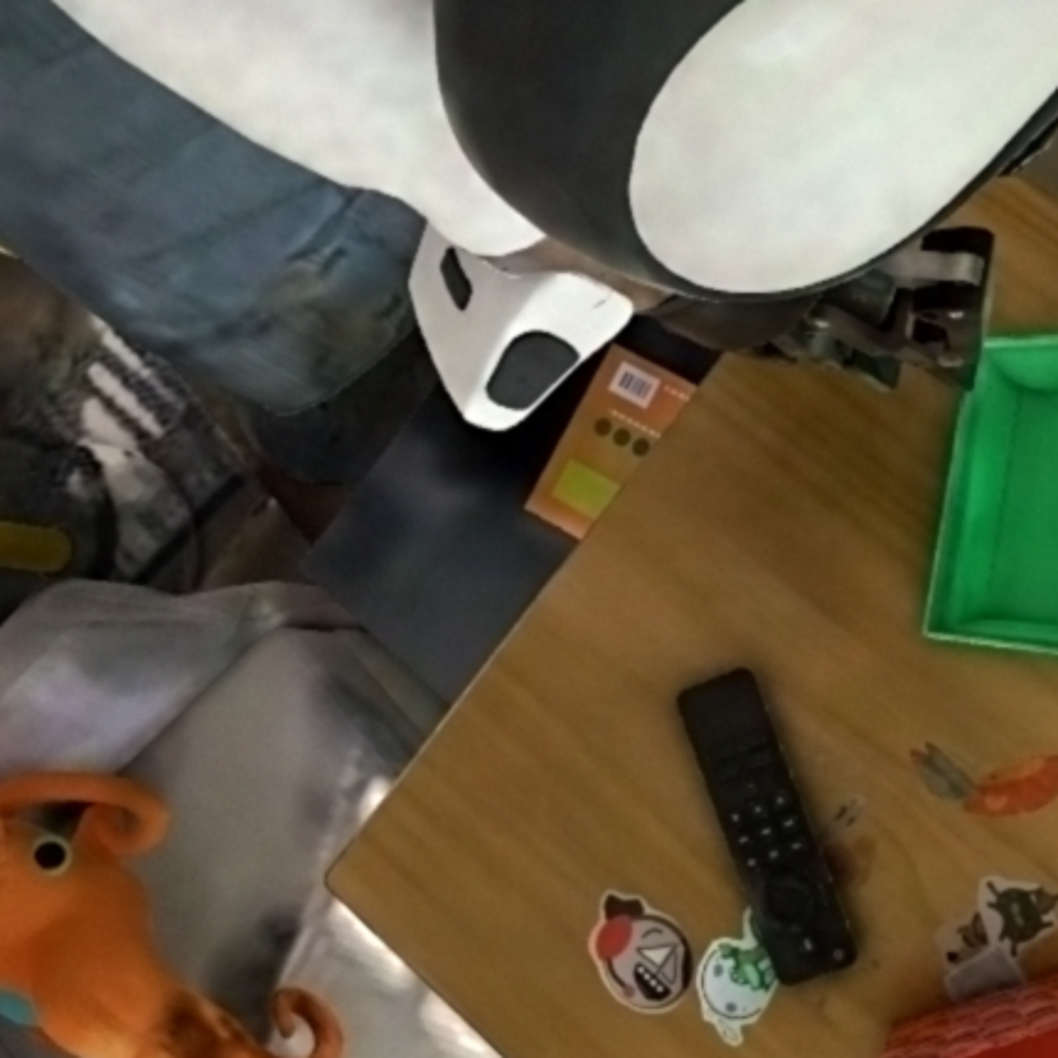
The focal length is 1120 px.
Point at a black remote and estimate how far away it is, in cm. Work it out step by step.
Location: (773, 884)
Endpoints: (710, 679), (821, 976)
Size in pixels = √((821 − 710)² + (976 − 679)²) = 317 px
Actual size ≈ 15.0 cm
Distance = focal length × actual size ÷ size in pixels = 1120 × 15.0 ÷ 317 = 53.0 cm
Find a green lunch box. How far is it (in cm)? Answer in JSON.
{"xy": [1022, 483], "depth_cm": 53.2}
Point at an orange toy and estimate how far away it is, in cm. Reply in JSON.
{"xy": [70, 943], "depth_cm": 103.0}
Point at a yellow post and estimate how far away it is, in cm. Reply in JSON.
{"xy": [52, 505], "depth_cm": 168.9}
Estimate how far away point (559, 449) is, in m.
1.148
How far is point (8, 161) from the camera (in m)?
0.546
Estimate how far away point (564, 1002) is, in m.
0.569
